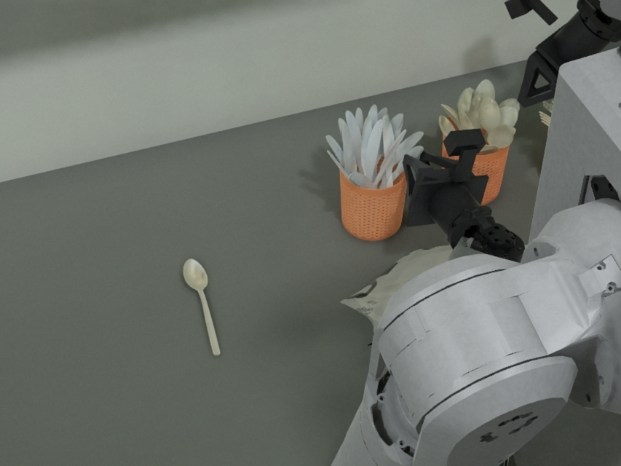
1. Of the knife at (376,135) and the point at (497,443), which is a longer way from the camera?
The knife at (376,135) lies farther out.
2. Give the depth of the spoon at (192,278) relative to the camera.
Approximately 1.95 m.
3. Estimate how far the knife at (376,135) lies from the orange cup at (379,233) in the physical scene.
Best guess: 0.14 m.
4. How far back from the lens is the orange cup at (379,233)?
Its depth is about 1.98 m.
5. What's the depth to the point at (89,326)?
The depth is 1.90 m.
